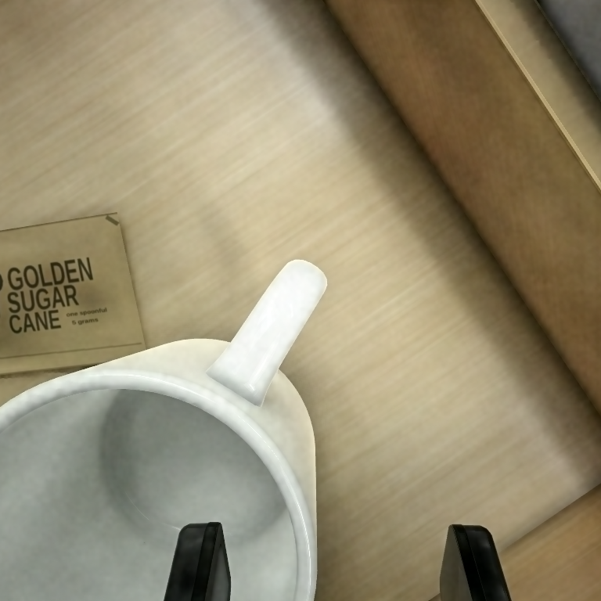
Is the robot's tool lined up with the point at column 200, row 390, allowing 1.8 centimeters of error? No
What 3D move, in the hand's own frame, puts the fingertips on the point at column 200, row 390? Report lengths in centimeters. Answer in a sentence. Move the gripper 2.6 centimeters left, 2.4 centimeters up and 1.6 centimeters forward.
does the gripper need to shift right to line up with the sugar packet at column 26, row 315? No
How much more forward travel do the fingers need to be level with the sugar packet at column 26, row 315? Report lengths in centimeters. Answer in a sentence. The sugar packet at column 26, row 315 lies ahead of the gripper tips, along the gripper axis, by 9.7 centimeters.
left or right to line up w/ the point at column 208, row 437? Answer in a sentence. The point at column 208, row 437 is positioned to the gripper's left.
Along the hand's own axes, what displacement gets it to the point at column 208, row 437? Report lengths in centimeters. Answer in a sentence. It's 4.2 centimeters left, 4.6 centimeters down and 7.2 centimeters forward in the gripper's frame.
